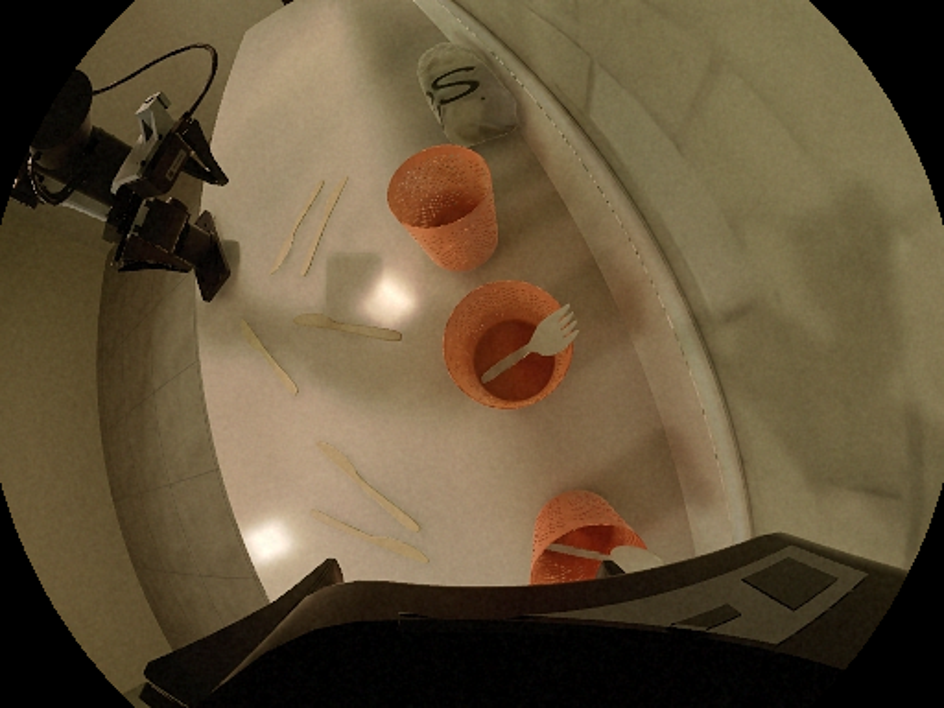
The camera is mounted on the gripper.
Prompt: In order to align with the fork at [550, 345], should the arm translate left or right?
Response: Right.

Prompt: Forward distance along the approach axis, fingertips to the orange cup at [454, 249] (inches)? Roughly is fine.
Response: 10 in.

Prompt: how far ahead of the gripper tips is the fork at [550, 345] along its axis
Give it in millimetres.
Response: 160 mm.

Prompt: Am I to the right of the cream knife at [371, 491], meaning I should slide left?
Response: Yes.

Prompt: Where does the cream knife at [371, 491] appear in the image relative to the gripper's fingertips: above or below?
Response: Above.

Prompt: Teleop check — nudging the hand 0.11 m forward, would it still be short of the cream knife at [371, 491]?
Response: Yes.

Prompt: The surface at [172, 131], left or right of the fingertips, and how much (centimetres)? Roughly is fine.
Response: Left 22 cm.

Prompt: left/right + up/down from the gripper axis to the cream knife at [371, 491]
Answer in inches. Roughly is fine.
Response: Left 4 in / down 6 in.

